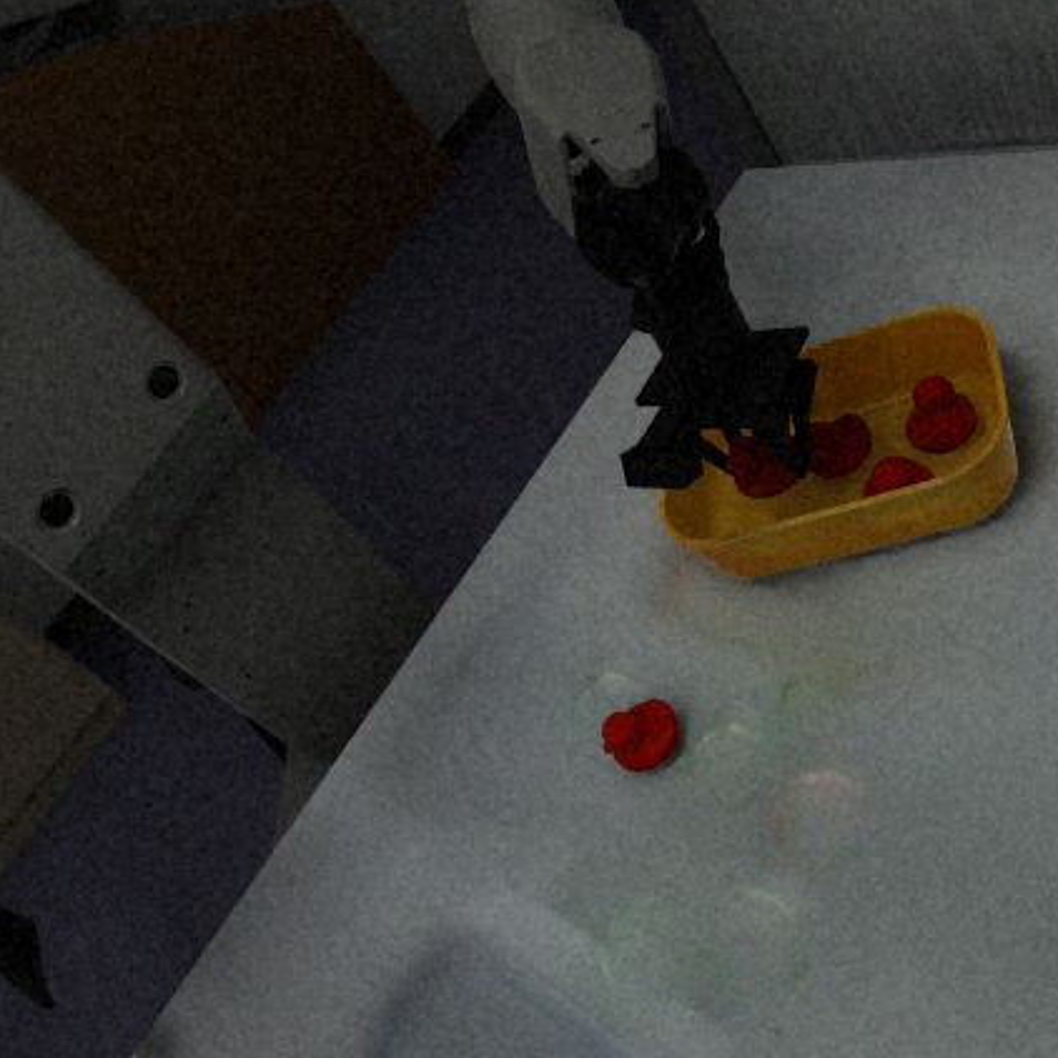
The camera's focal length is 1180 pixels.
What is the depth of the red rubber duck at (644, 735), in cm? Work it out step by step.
Actual span ≈ 5.3 cm
Edges: (606, 751), (679, 722)
Span in pixels = √((679 − 606)² + (751 − 722)²) = 79 px
Distance = focal length × actual span ÷ span in pixels = 1180 × 5.3 ÷ 79 = 79.2 cm
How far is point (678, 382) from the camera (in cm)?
76.7
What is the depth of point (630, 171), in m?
0.668
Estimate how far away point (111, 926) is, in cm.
221.0
